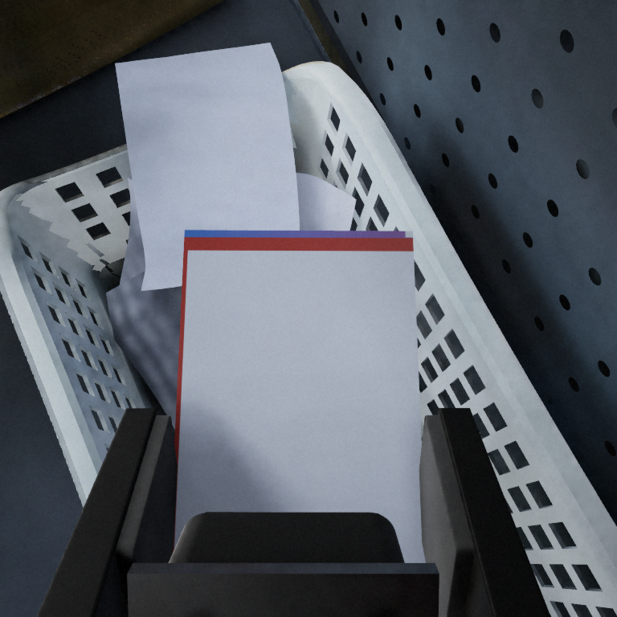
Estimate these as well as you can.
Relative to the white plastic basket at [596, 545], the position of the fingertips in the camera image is higher.
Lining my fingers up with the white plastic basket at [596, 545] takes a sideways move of 0.08 metres to the right.
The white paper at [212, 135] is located 0.13 metres from the end effector's fingertips.
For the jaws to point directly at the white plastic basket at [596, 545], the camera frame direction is down.
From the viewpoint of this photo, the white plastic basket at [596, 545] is 0.18 metres away.
